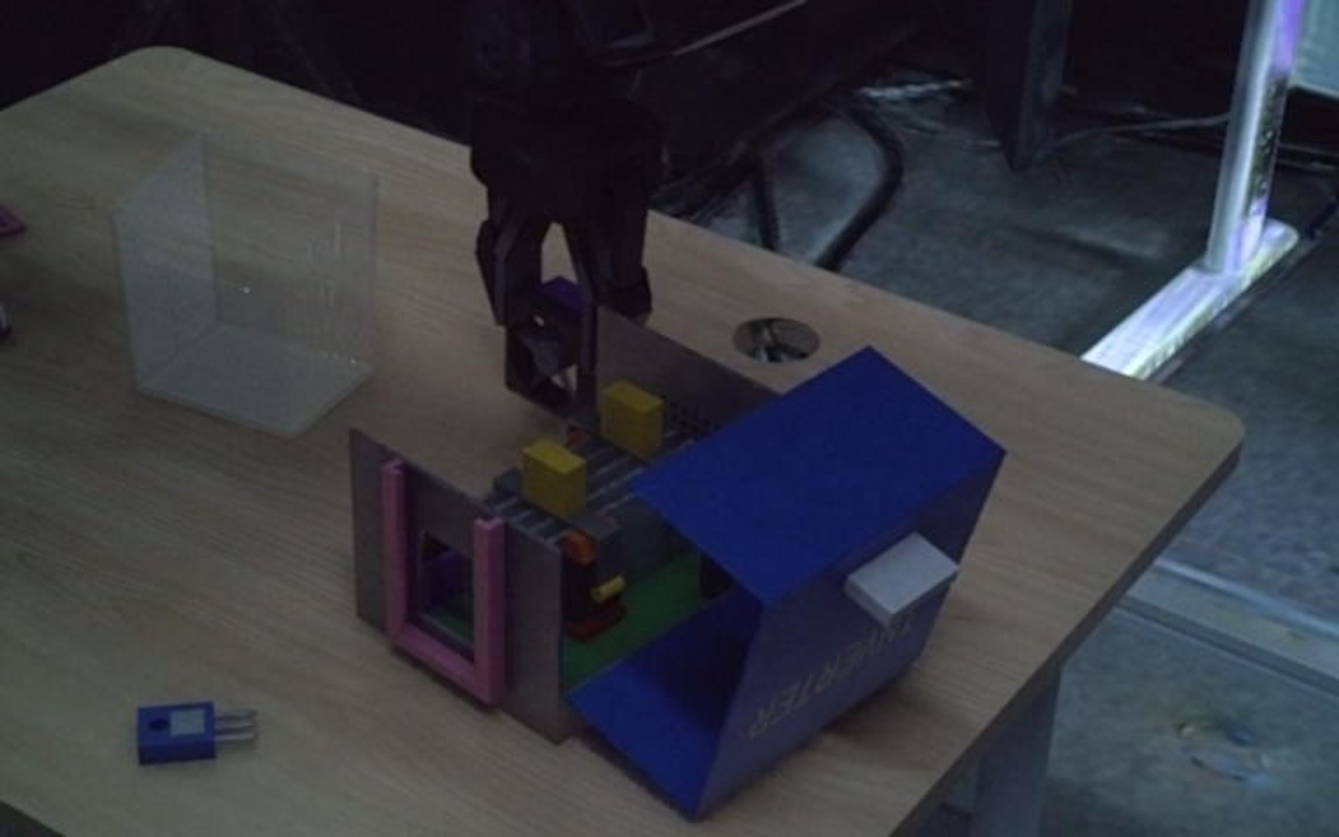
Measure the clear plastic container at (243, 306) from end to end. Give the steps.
Physical span ≈ 15.0 cm
Endpoints: (238, 421), (244, 138)
Apparent span = √((244 − 238)² + (421 − 138)²) = 283 px
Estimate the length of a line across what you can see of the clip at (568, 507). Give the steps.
Physical span ≈ 6.3 cm
Endpoints: (523, 458), (620, 564)
Apparent span = √((620 − 523)² + (564 − 458)²) = 144 px
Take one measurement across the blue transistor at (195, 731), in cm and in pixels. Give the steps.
Physical span ≈ 5.0 cm
Endpoints: (137, 736), (257, 726)
Apparent span = √((257 − 137)² + (736 − 726)²) = 120 px
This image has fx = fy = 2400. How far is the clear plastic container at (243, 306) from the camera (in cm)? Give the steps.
Depth = focal length × physical span ÷ apparent span = 2400 × 15.0 ÷ 283 = 127.2 cm
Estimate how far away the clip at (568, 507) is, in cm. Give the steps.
Depth = focal length × physical span ÷ apparent span = 2400 × 6.3 ÷ 144 = 105.0 cm
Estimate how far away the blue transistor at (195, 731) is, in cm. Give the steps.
Depth = focal length × physical span ÷ apparent span = 2400 × 5.0 ÷ 120 = 100.0 cm
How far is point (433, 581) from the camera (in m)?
1.072
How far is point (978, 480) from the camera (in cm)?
99.0
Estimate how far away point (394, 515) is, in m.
1.027
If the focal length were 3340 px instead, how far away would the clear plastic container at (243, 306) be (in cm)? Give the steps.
Depth = focal length × physical span ÷ apparent span = 3340 × 15.0 ÷ 283 = 177.0 cm
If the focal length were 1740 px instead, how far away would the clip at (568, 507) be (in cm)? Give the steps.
Depth = focal length × physical span ÷ apparent span = 1740 × 6.3 ÷ 144 = 76.1 cm
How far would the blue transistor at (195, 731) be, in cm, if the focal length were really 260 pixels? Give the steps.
Depth = focal length × physical span ÷ apparent span = 260 × 5.0 ÷ 120 = 10.8 cm
